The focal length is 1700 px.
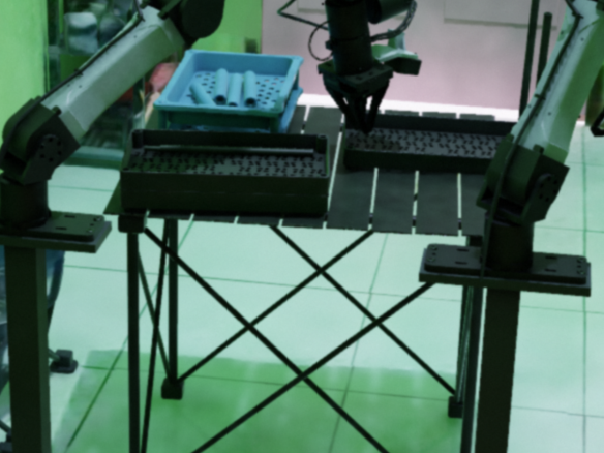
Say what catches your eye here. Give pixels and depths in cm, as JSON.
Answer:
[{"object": "black tray", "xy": [293, 183], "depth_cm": 224.8}, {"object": "blue rod", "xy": [231, 102], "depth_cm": 248.2}]

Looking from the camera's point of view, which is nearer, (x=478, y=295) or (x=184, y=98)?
(x=478, y=295)

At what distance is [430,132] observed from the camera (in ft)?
8.479

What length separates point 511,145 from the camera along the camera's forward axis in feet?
6.770

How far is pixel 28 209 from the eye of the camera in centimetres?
214.6

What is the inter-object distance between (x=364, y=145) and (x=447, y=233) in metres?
0.326

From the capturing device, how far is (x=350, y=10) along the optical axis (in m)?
2.345

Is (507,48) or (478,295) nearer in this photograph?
(478,295)

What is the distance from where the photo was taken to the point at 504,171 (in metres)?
2.054

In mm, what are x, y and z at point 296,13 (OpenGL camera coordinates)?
(-14, 531, -4234)

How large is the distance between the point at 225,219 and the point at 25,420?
381 mm

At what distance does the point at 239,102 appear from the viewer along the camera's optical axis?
2538 millimetres

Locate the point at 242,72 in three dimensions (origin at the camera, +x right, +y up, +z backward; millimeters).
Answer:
(-94, 242, -2671)

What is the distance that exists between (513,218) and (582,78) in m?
0.190

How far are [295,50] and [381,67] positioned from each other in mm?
1890

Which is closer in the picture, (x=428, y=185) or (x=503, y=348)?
(x=503, y=348)

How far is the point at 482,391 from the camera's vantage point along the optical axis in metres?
2.154

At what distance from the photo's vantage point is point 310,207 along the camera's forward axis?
226.2 cm
